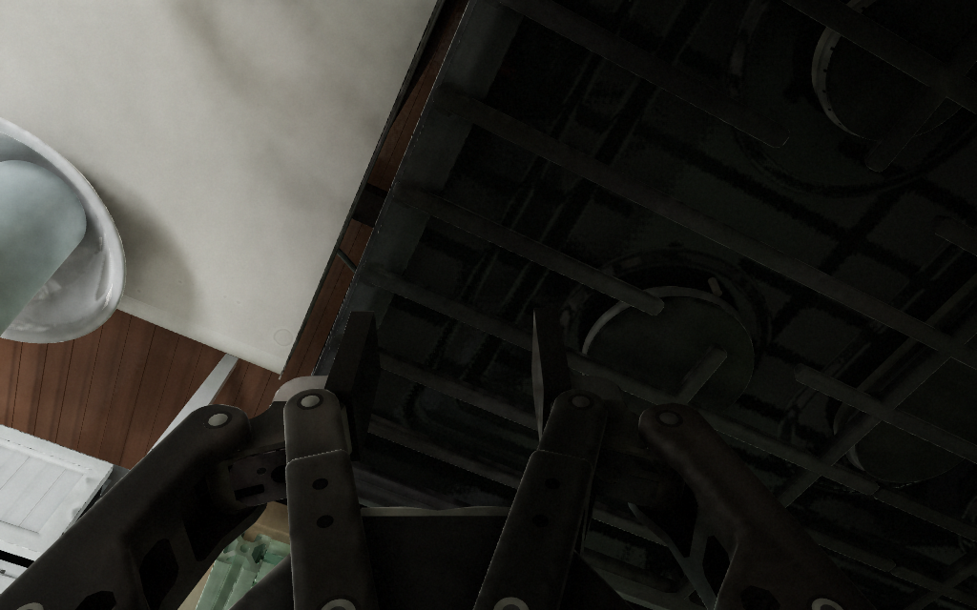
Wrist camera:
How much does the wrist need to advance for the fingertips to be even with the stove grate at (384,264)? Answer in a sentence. The approach depth from the fingertips to the stove grate at (384,264) is about 14.6 centimeters.
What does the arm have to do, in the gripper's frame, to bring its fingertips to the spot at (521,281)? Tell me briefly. Move 2.9 centimeters right, 8.0 centimeters down and 18.7 centimeters forward.
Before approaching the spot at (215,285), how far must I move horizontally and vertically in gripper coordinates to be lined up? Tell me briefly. Move 15.4 centimeters left and 8.1 centimeters down.
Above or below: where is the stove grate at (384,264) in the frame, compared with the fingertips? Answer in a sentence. The stove grate at (384,264) appears above the fingertips in the frame.
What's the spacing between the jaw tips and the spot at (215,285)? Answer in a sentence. Measured at the fingertips, my distance to the spot at (215,285) is 25.3 centimeters.
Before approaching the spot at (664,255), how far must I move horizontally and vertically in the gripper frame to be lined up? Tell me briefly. Move the gripper 11.6 centimeters right and 6.8 centimeters down.
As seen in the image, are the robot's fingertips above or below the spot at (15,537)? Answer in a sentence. In the image, the robot's fingertips are above the spot at (15,537).
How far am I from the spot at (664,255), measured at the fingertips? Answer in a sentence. Measured at the fingertips, my distance to the spot at (664,255) is 24.0 centimeters.
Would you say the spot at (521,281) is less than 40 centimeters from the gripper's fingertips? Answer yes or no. Yes
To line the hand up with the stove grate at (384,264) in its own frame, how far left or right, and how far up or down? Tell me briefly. Go 4.5 centimeters left and 4.8 centimeters down.
